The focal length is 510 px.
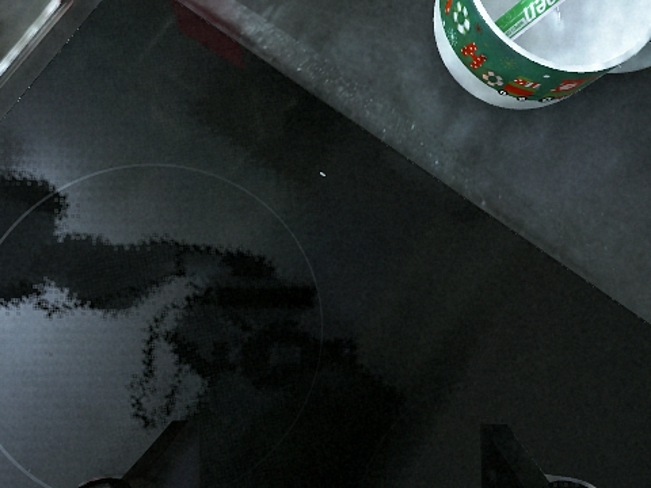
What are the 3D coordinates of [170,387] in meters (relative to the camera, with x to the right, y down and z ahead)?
(-0.093, 0.086, 0.311)

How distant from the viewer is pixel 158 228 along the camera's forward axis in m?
0.321

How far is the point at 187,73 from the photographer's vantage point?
0.334 metres

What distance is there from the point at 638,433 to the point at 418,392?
0.155 m

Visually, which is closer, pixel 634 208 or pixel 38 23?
pixel 38 23

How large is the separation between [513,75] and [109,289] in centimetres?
26.8

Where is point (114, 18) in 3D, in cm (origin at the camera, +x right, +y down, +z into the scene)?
(-13.4, -14.4, 33.3)

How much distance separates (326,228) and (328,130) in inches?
2.56

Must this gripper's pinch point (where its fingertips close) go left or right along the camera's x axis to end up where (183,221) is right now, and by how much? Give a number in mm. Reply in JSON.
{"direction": "left", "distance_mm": 93}

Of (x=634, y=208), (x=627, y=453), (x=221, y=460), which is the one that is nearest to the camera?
(x=221, y=460)

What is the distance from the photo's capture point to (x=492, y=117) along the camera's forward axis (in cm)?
35.7

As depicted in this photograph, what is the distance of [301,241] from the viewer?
329 mm

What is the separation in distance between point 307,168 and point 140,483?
24.3 centimetres

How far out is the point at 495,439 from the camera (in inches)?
5.30

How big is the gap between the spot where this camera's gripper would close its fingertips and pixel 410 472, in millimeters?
183

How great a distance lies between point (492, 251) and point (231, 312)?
6.93 inches

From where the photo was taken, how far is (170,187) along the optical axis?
325 mm

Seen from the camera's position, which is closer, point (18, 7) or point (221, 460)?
point (221, 460)

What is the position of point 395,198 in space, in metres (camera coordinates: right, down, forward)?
(0.046, -0.030, 0.338)

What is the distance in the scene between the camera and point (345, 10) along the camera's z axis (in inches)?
14.00

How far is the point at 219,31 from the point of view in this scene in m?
0.339

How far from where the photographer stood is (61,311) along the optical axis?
0.310m

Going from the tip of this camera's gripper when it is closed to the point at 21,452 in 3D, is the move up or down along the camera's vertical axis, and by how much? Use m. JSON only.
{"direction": "down", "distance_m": 0.057}

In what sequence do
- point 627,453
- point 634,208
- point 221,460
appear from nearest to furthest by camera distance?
1. point 221,460
2. point 627,453
3. point 634,208

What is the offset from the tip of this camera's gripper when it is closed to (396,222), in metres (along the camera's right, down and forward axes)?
(0.042, -0.075, 0.173)

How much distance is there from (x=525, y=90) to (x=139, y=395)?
29.2 centimetres
